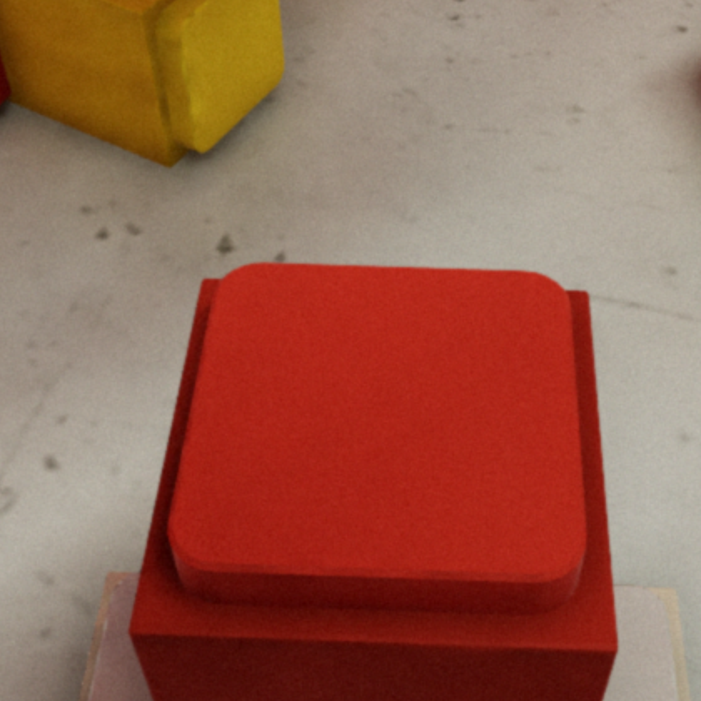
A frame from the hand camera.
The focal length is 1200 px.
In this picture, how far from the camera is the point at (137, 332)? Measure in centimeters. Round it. 19
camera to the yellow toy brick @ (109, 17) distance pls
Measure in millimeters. 190
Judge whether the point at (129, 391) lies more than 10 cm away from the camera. yes
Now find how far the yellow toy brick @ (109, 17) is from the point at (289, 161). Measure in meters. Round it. 0.04
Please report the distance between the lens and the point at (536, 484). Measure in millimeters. 79
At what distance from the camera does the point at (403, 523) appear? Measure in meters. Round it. 0.08
